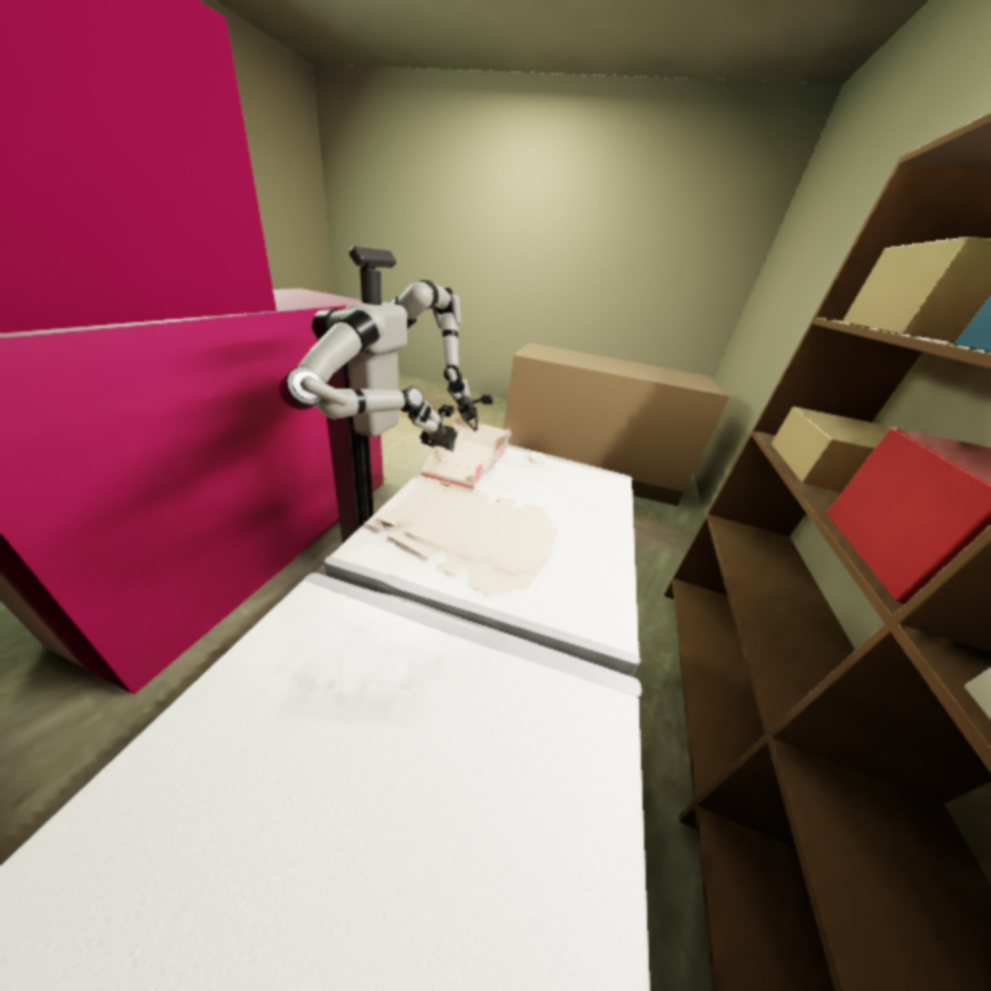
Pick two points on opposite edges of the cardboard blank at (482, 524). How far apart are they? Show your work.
True size ≈ 43.7 cm
Edge pixels: (404, 498), (551, 547)
Size in the image = √((551 - 404)² + (547 - 498)²) = 155 px
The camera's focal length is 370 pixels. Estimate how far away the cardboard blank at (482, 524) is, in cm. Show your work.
Distance from the camera = focal length · true size / size in the image = 370 · 43.7 / 155 = 104.3 cm
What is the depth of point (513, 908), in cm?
42.0
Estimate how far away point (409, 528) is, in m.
0.947
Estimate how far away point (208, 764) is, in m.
0.495
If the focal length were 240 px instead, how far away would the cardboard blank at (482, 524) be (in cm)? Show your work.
Distance from the camera = focal length · true size / size in the image = 240 · 43.7 / 155 = 67.7 cm
